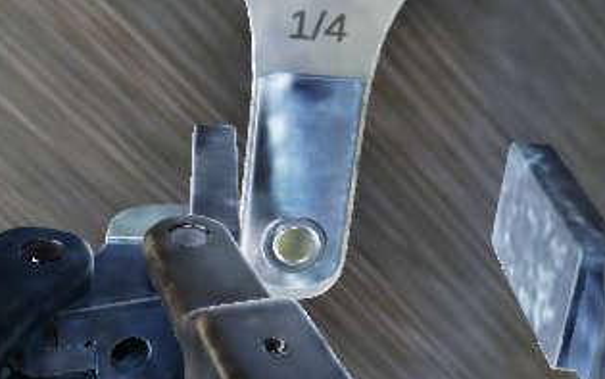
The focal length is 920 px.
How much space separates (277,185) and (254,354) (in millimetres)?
97

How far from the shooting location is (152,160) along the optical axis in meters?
0.216

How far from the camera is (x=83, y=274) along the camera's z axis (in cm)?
11.3

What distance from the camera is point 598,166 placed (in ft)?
0.750

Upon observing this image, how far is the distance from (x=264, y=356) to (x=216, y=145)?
0.066m

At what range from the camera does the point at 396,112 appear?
217mm

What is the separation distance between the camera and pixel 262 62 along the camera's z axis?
180 millimetres

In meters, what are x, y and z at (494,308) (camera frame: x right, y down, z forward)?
(0.048, 0.030, 0.245)

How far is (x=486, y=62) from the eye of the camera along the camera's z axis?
21.3 cm

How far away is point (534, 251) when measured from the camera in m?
0.153

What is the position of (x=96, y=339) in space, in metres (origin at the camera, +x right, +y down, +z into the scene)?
(-0.026, 0.019, 0.116)

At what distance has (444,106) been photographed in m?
0.217

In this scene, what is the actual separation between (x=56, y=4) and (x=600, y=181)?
0.442ft

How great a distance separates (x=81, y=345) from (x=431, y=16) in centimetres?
12.2

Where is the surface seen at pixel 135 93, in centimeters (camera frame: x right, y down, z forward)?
(-3.8, -2.2, 20.8)

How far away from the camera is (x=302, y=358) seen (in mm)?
94
